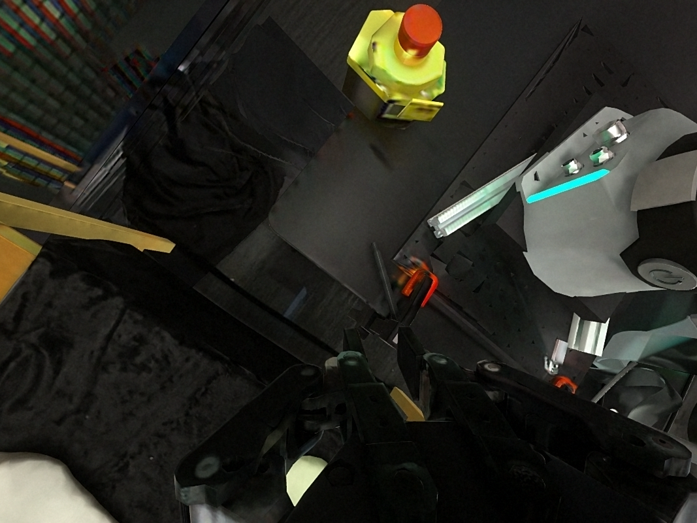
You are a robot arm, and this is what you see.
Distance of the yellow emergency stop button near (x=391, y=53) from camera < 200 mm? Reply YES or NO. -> NO
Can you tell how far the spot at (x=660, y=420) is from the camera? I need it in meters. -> 0.446 m
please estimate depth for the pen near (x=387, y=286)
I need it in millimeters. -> 365 mm
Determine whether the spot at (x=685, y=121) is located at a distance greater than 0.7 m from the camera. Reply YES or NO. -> NO
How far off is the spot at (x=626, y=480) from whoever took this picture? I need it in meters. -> 0.081 m
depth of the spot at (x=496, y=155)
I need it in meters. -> 0.403 m
